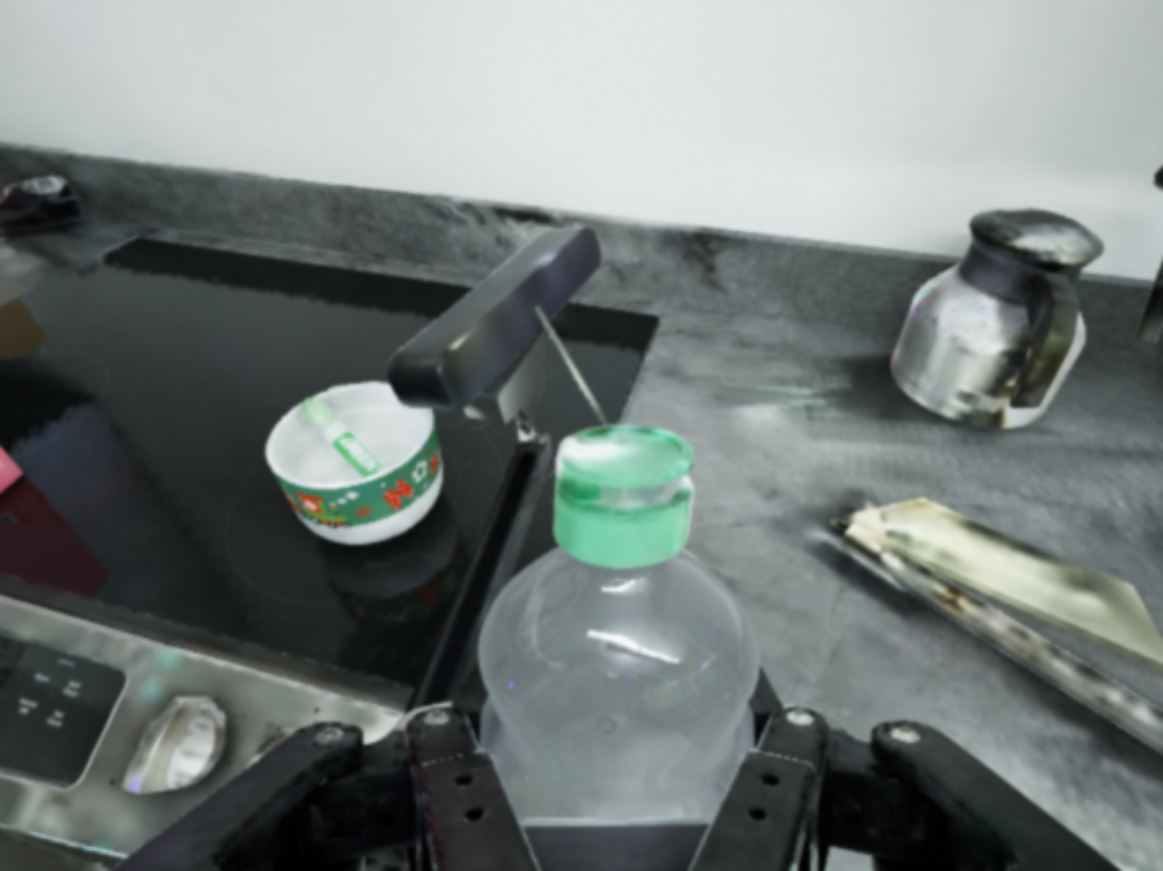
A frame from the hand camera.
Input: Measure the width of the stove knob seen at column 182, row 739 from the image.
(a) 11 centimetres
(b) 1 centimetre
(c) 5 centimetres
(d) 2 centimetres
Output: c
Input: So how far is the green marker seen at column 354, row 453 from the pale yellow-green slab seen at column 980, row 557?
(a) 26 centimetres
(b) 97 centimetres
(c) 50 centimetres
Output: c
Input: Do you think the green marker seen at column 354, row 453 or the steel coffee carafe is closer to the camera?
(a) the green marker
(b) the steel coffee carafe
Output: a
